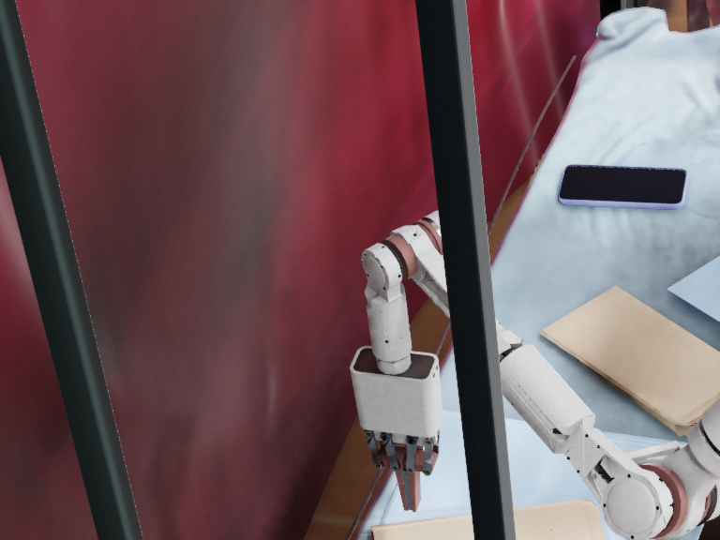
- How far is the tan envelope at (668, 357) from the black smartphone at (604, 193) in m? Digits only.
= 0.34
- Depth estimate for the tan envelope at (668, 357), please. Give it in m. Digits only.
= 2.67
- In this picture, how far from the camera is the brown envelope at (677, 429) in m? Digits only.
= 2.59
